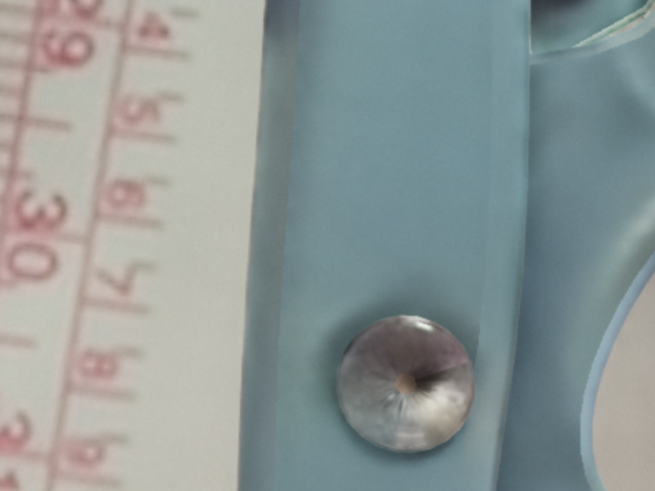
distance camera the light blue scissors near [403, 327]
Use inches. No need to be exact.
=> 4
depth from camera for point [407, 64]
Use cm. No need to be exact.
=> 11
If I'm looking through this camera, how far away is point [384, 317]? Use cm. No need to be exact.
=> 11
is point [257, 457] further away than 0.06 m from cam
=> Yes.
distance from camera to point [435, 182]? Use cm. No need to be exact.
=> 11
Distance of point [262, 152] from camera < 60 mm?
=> No.
